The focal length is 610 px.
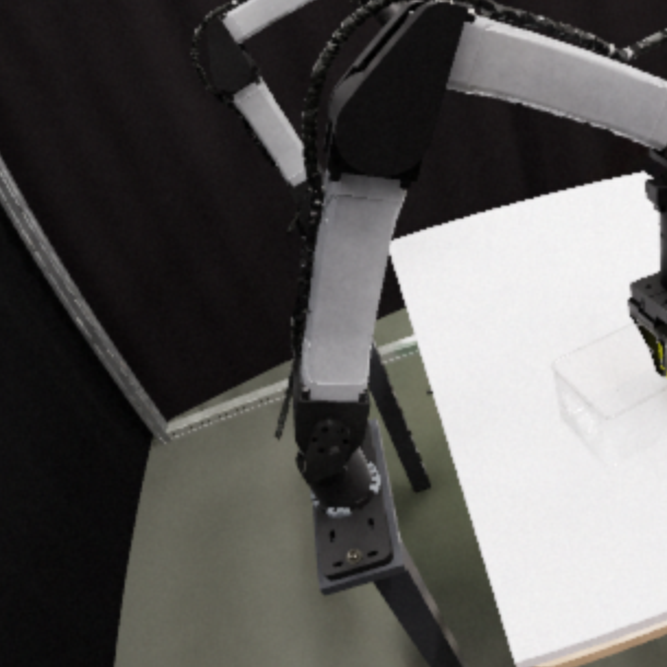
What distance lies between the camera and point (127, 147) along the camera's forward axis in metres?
1.704

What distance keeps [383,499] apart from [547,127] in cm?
160.3

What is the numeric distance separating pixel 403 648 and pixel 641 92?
3.690ft

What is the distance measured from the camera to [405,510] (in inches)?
56.63

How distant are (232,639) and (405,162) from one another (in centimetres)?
126.9

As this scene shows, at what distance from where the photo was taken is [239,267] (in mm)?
1968

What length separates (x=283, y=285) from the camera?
2.054 metres

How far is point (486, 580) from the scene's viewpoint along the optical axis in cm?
119.3

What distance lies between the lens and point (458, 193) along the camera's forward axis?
1.986 m

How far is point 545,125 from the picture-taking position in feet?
5.927

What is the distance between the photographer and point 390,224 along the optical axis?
0.438m

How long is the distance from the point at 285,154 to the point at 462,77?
67.8 centimetres

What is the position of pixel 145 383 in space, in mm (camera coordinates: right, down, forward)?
(-666, 157, 2092)

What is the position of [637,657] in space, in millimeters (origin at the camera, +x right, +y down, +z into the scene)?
(561, 596, 918)

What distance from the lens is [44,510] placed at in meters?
1.398

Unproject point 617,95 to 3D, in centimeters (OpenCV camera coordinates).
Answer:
(19.3, -18.1, 38.6)
